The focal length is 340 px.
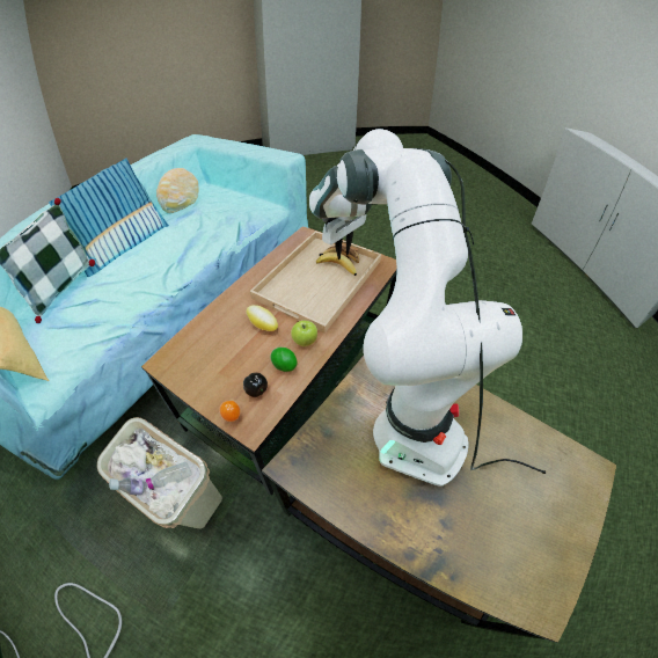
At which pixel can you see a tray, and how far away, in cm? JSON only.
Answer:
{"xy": [283, 290], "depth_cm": 119.5}

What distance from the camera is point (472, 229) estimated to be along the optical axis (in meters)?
2.337

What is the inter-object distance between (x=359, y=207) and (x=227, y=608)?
1.381 meters

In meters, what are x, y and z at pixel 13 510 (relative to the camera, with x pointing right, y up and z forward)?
(-1.412, -0.852, 0.936)

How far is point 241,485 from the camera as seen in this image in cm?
118.5

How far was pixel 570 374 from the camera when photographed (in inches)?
59.92

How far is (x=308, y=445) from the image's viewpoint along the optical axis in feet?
2.425

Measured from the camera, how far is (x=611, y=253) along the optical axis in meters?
1.753

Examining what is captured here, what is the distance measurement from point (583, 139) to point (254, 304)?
2.361m

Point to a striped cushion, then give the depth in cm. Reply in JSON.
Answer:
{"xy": [117, 197], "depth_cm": 128.7}

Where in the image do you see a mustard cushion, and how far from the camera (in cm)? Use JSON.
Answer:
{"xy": [0, 324], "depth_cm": 88.6}

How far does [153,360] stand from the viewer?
0.989 metres

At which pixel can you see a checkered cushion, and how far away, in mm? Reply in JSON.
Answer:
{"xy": [42, 247], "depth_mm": 1029}

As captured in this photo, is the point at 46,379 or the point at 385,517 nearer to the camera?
the point at 385,517

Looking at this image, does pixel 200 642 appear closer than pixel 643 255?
Yes

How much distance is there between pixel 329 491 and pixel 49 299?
4.352 ft

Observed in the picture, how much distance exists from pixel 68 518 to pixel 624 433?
2626 mm

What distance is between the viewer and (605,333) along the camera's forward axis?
1.712 meters

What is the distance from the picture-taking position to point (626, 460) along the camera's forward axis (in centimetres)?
118.1

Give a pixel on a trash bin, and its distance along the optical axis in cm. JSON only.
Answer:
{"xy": [190, 492], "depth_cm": 82.5}

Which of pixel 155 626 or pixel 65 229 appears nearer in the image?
pixel 155 626

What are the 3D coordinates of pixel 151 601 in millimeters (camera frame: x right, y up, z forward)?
(-620, -990, 846)
